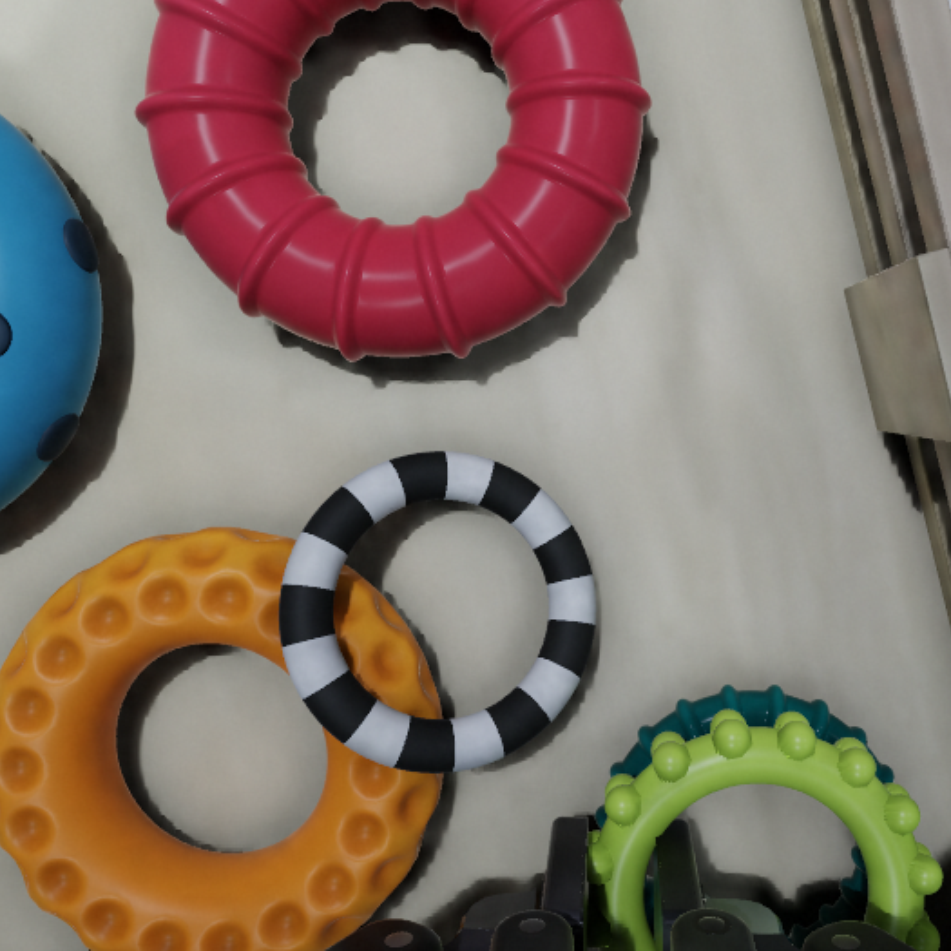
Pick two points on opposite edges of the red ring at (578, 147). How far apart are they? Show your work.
Physical span ≈ 8.9 cm
Opposite edges: (147, 134), (640, 134)
Span in the image = 640 − 147 = 493 px
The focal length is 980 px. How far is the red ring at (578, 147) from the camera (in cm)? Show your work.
Distance from the camera = focal length × physical span / span in the image = 980 × 8.9 / 493 = 17.7 cm
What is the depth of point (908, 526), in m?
0.205
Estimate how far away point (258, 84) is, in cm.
18.0
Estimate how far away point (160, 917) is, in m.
0.185
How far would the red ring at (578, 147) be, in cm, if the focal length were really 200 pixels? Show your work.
Distance from the camera = focal length × physical span / span in the image = 200 × 8.9 / 493 = 3.6 cm
